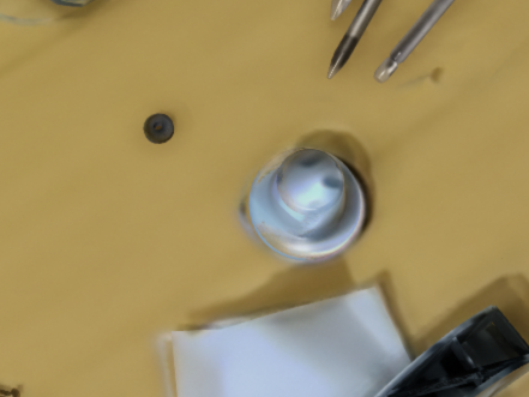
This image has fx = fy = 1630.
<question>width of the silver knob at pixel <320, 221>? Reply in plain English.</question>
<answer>I'd put it at 1.3 inches.</answer>
